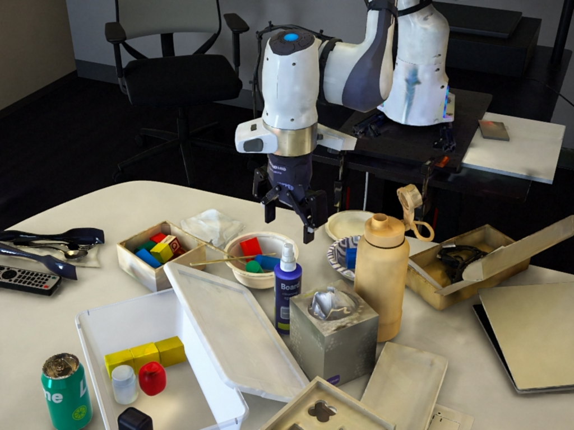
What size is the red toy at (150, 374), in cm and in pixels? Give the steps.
Actual span ~ 5.4 cm
Endpoints: (145, 364), (159, 392)
Apparent span = sqrt((159 - 145)**2 + (392 - 364)**2) = 31 px
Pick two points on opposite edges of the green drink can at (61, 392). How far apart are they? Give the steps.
Actual span ~ 6.4 cm
Endpoints: (44, 396), (87, 387)
Apparent span = sqrt((87 - 44)**2 + (396 - 387)**2) = 44 px
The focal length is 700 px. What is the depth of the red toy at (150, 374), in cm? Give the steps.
Depth = focal length * actual span / apparent span = 700 * 5.4 / 31 = 121.9 cm
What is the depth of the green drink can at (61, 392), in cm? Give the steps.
Depth = focal length * actual span / apparent span = 700 * 6.4 / 44 = 101.8 cm
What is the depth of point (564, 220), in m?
1.328
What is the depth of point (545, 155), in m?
1.579
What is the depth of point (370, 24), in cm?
106.6
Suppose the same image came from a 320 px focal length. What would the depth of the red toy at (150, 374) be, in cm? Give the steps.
Depth = focal length * actual span / apparent span = 320 * 5.4 / 31 = 55.7 cm
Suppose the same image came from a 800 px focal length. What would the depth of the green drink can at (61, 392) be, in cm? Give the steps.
Depth = focal length * actual span / apparent span = 800 * 6.4 / 44 = 116.4 cm
